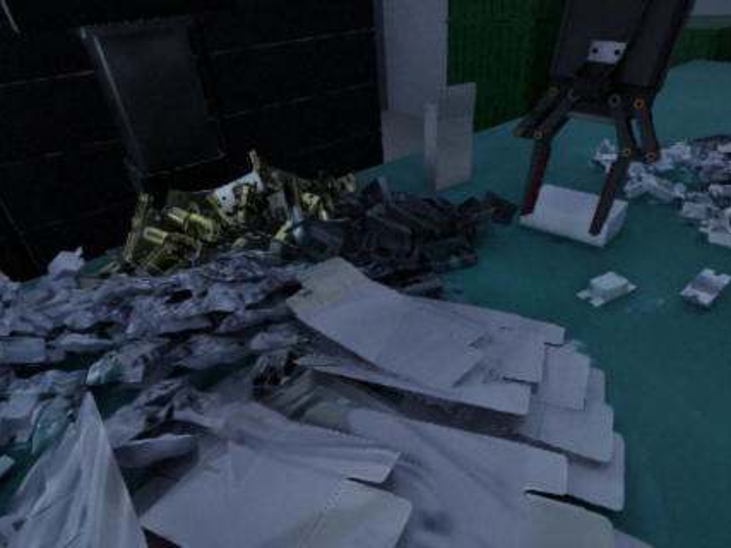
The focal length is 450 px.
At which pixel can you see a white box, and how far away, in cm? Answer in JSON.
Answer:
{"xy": [442, 149], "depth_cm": 69.3}

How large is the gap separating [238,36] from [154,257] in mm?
1058

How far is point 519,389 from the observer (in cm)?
34.1

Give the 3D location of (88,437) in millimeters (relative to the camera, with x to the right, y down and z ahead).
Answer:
(-177, 104, 297)

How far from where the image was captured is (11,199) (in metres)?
1.198

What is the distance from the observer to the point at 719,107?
38.57 inches

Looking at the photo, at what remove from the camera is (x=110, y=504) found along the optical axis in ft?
0.805

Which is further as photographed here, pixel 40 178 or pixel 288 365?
pixel 40 178

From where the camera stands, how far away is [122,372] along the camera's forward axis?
1.241 feet

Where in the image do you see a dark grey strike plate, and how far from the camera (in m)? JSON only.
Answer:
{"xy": [456, 261], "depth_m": 0.533}

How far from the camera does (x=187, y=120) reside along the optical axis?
80.9 cm

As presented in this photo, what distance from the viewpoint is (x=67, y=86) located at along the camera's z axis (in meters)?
1.168

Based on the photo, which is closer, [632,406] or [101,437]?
[101,437]

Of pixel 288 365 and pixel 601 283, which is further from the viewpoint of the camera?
pixel 601 283

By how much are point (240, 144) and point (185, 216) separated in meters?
1.032

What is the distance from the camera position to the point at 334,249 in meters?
0.549

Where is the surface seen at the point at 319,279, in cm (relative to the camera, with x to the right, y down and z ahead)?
(-4.6, 0.6, 45.3)

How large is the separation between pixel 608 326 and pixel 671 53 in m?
0.241

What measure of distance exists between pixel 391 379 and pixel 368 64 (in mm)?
1530
